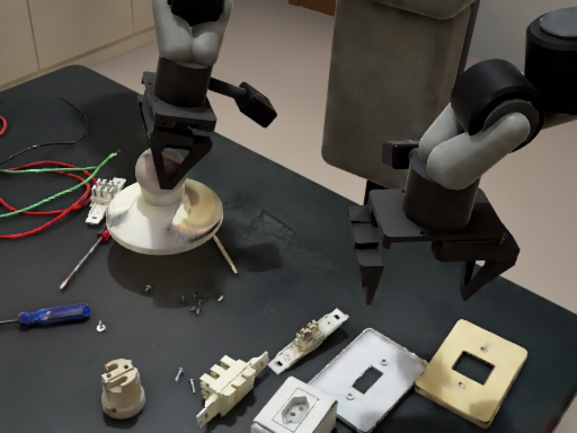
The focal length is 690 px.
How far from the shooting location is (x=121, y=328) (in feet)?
2.484

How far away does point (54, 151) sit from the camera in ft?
3.391

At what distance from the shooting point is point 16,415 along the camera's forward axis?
66.0 centimetres

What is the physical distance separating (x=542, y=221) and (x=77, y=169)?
1642 mm

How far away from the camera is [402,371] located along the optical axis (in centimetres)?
72.7

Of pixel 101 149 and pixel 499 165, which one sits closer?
pixel 101 149

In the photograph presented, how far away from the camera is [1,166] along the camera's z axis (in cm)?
99.5

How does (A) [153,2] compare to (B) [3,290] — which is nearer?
(A) [153,2]

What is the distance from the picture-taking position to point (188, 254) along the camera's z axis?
86.3 cm

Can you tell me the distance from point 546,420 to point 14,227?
0.670 metres

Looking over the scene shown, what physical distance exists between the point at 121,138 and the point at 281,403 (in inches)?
23.08

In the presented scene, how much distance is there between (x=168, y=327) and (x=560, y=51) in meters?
0.492

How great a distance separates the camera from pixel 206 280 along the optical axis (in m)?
0.827

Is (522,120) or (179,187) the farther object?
(179,187)

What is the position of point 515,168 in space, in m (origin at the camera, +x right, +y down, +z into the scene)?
(0.804, -0.170, 2.437)

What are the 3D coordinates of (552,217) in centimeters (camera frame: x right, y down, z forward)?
(85.0, 0.2, 221.5)

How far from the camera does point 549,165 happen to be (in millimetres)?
2469
